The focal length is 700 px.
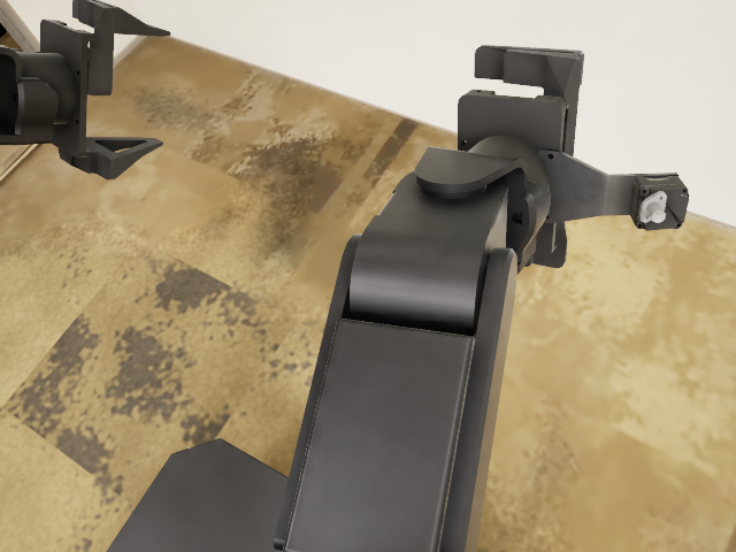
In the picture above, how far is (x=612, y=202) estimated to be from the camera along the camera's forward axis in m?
0.410

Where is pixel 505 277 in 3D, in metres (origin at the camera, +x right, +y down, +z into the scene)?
(0.060, 0.001, 0.304)

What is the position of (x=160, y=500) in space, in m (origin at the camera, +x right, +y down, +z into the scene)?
(-0.338, 0.366, 1.139)

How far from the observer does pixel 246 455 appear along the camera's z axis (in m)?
1.148

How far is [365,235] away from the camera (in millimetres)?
324

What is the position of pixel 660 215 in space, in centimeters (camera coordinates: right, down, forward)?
(15.7, -3.2, 37.6)

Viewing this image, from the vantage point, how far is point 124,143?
26.15 inches

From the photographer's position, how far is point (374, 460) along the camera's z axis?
0.282 m

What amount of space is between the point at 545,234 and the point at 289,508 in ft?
0.801

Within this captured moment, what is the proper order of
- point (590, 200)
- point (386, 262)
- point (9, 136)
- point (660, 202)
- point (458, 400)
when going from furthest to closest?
point (9, 136) > point (590, 200) > point (660, 202) > point (386, 262) > point (458, 400)

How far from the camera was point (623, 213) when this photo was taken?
412mm

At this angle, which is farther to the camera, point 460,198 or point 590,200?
point 590,200

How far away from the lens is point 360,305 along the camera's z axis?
1.040 feet

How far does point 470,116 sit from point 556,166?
61mm

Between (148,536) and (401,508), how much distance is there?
0.971 m

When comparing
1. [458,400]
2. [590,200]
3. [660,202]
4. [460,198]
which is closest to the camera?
[458,400]

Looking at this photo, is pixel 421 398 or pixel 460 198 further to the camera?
pixel 460 198

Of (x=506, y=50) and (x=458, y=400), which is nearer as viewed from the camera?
(x=458, y=400)

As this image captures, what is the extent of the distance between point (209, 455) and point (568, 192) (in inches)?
35.60

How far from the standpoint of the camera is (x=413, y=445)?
0.280 meters

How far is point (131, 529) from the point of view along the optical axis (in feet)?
3.689

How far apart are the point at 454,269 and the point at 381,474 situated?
0.091 meters

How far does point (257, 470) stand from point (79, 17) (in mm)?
764
